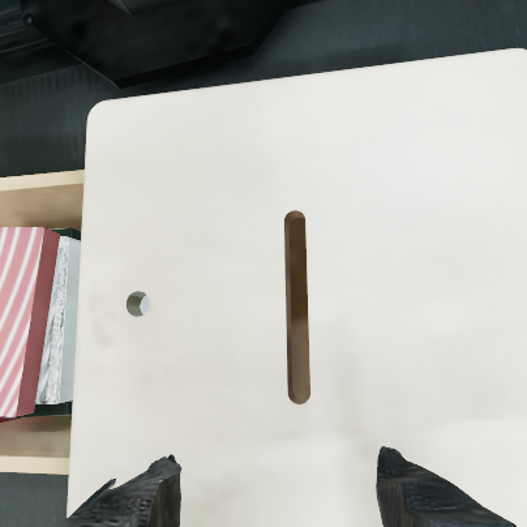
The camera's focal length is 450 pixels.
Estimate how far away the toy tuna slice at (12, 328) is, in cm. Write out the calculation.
Physical size ≈ 7.4 cm
Opposite edges: (1, 415), (25, 227)
Size in pixels = √((25 - 1)² + (415 - 227)²) = 190 px
Distance = focal length × physical size / size in pixels = 450 × 7.4 / 190 = 17.5 cm
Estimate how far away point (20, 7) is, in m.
0.293
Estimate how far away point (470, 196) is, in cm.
13.2
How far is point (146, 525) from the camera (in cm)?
7.4
